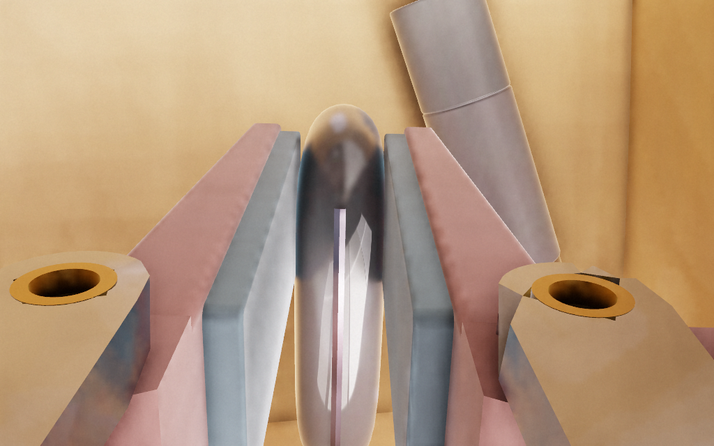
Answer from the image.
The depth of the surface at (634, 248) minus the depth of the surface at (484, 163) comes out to 1.2 in.
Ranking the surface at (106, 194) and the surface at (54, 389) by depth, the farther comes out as the surface at (106, 194).
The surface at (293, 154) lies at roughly 3.8 in from the camera.
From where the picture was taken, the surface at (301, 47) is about 6.9 in away.
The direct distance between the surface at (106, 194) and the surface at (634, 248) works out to 5.4 in.
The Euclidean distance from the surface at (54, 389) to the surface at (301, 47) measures 5.9 in.
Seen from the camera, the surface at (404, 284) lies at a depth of 2.5 in.
